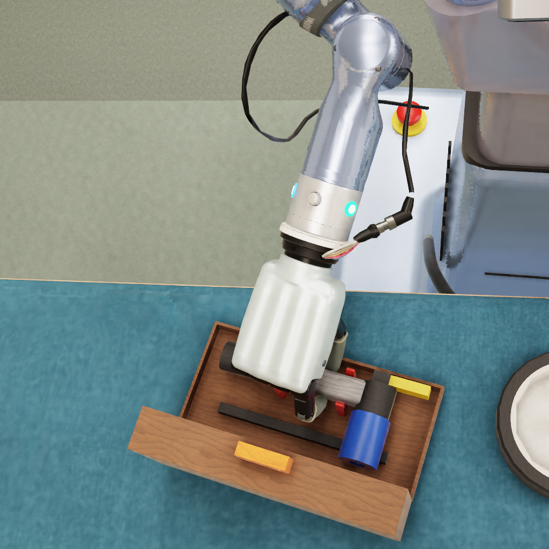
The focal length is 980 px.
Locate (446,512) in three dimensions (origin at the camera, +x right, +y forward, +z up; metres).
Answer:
(0.159, 0.902, -0.219)

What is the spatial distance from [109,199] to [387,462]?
121.8cm

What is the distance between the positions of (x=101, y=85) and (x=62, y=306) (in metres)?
1.18

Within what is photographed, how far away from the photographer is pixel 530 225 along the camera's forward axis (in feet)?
3.60

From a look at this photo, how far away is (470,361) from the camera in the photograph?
955 mm

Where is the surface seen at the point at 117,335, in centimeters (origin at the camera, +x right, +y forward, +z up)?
(-16.2, 101.4, -6.3)

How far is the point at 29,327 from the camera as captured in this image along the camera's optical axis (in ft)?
3.38

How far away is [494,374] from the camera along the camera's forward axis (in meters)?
0.95

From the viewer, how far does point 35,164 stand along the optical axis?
2.06 metres

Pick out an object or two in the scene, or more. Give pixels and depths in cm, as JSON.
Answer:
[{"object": "blue hollow cylinder", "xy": [372, 427], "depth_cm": 89.2}]

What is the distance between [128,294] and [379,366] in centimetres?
27.4

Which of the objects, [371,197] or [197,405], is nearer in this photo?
[197,405]

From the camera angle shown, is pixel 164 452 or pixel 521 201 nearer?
pixel 164 452

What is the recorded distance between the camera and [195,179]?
2.00m

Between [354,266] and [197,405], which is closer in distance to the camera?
[197,405]

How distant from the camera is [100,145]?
2.06 m

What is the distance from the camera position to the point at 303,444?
940 mm

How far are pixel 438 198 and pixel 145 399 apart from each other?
0.77 m
